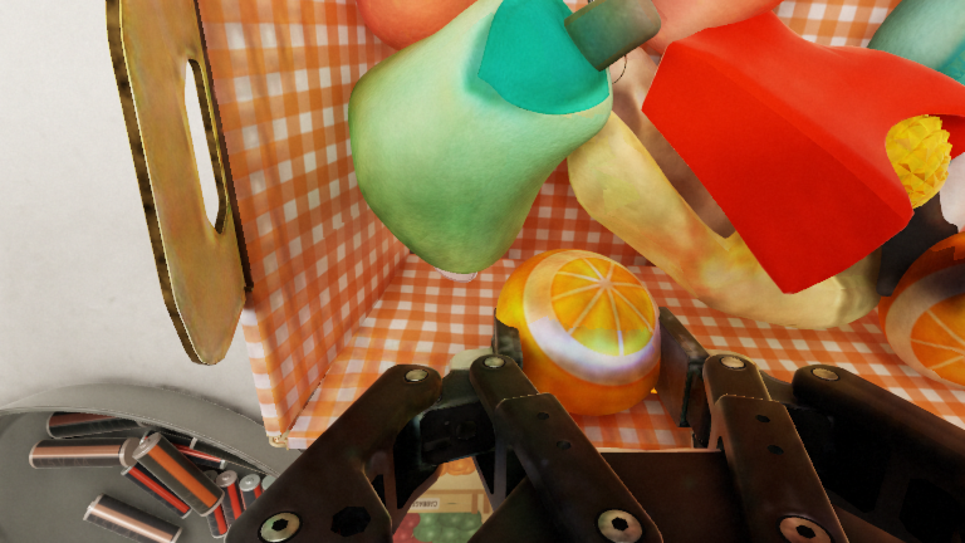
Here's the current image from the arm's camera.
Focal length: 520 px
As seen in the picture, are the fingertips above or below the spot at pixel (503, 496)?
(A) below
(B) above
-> B
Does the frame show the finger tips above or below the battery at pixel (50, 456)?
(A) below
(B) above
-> B
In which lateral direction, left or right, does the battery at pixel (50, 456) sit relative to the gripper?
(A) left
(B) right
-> A
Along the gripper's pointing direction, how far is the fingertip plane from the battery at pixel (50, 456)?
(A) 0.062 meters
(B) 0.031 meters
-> A
